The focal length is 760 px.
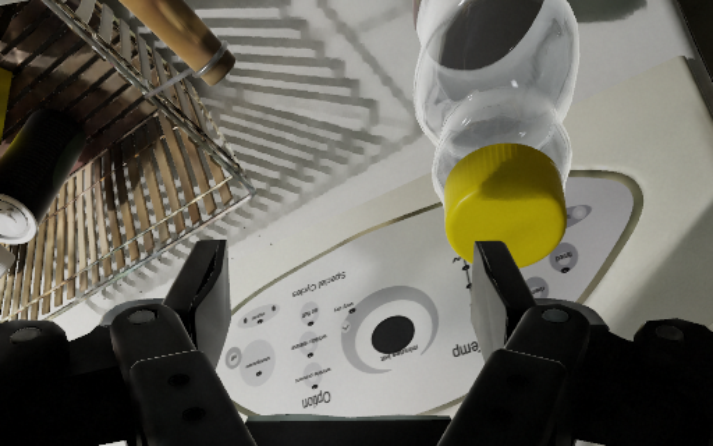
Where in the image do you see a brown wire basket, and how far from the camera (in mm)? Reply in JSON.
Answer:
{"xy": [174, 21], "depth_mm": 319}

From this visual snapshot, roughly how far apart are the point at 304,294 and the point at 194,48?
0.27 meters

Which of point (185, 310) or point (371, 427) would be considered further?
point (185, 310)

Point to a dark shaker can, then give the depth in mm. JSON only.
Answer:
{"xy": [21, 193], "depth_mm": 454}

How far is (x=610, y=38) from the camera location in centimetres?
45.0

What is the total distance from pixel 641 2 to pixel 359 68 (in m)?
0.17

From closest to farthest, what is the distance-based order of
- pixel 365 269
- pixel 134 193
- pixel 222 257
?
pixel 222 257
pixel 134 193
pixel 365 269

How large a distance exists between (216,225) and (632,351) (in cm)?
47.9

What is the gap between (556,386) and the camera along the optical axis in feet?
0.35

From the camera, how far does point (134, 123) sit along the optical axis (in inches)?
20.18

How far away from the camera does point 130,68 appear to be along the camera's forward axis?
0.40 metres

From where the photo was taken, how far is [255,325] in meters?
0.58

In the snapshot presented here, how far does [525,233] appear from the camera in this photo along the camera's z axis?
9.08 inches

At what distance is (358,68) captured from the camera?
1.571 feet

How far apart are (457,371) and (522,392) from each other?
37.8 cm

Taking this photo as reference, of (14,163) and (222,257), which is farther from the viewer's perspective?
(14,163)

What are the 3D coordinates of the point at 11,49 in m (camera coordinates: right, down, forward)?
(-0.224, -0.113, 0.491)

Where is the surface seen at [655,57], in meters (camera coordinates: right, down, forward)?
(0.180, -0.100, 0.456)

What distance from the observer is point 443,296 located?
495mm
